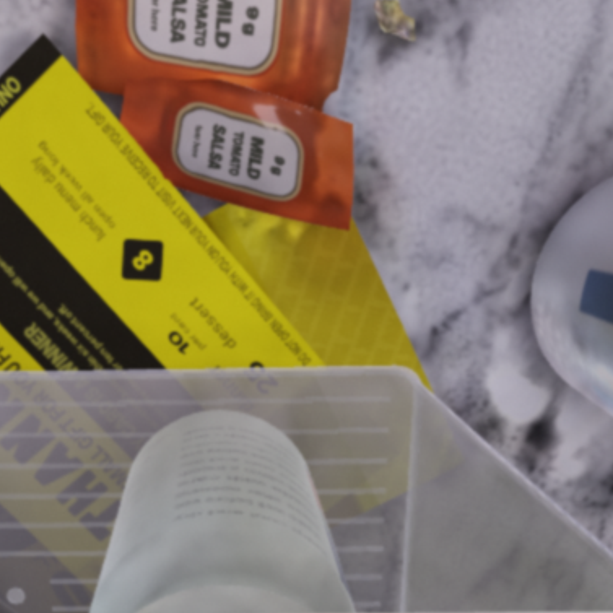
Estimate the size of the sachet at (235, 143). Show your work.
Physical size ≈ 6.4 cm
Endpoints: (120, 115), (352, 173)
Apparent size = sqrt((352 - 120)^2 + (173 - 115)^2) = 239 px
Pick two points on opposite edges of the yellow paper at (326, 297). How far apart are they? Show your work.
Physical size ≈ 2.9 cm
Endpoints: (292, 326), (372, 259)
Apparent size = sqrt((372 - 292)^2 + (326 - 259)^2) = 104 px
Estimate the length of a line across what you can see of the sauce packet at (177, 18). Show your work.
Physical size ≈ 7.0 cm
Endpoints: (76, 6), (346, 39)
Apparent size = sqrt((346 - 76)^2 + (39 - 6)^2) = 272 px
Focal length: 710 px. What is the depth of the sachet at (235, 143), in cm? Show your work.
Depth = focal length * physical size / apparent size = 710 * 6.4 / 239 = 19.0 cm
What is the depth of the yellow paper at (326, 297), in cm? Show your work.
Depth = focal length * physical size / apparent size = 710 * 2.9 / 104 = 19.8 cm
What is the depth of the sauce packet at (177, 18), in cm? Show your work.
Depth = focal length * physical size / apparent size = 710 * 7.0 / 272 = 18.3 cm
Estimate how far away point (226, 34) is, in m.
0.180
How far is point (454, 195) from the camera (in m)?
0.196
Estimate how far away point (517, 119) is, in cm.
19.2
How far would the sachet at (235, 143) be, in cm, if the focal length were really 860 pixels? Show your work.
Depth = focal length * physical size / apparent size = 860 * 6.4 / 239 = 23.0 cm
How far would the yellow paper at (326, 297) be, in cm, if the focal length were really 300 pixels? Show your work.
Depth = focal length * physical size / apparent size = 300 * 2.9 / 104 = 8.4 cm
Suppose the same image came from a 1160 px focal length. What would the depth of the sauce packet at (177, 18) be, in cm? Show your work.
Depth = focal length * physical size / apparent size = 1160 * 7.0 / 272 = 29.9 cm
